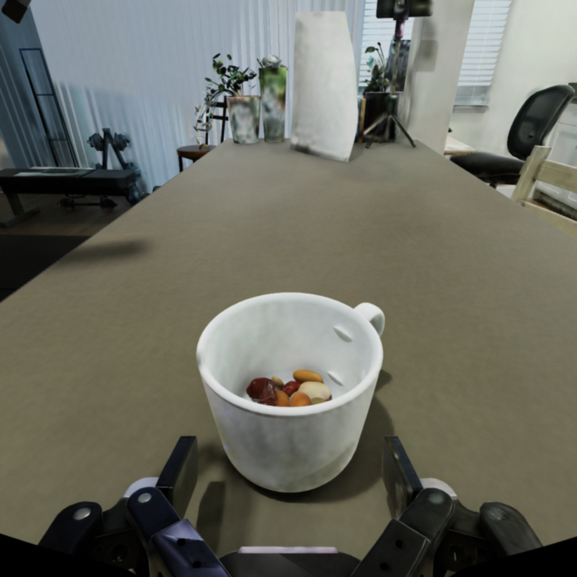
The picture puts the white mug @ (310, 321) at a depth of 0.22 meters.
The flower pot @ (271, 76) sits 1.05 meters from the camera.
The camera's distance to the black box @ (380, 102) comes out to 1.09 meters.
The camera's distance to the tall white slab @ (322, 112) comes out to 0.94 meters.
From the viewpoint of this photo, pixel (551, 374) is 0.26 meters away.
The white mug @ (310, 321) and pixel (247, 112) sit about 1.04 meters from each other.
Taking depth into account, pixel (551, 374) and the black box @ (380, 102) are 1.04 meters apart.
